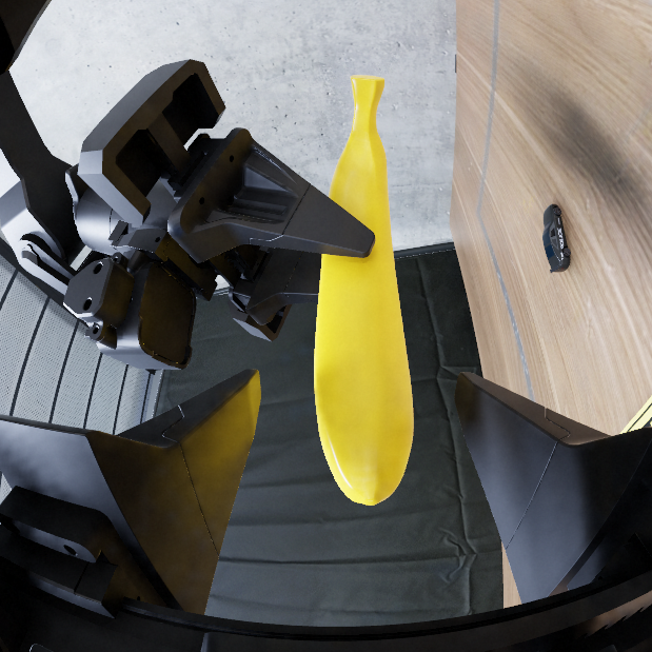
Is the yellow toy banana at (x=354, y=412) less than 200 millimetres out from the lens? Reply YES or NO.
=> YES.
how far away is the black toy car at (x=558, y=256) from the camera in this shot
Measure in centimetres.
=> 29.5 centimetres.
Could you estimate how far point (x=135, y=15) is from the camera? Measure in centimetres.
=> 43.2 centimetres.
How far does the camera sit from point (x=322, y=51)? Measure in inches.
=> 21.7 inches.
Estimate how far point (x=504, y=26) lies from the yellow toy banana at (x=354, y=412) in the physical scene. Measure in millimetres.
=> 509 millimetres.
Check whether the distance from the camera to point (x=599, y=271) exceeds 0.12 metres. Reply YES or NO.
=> YES.
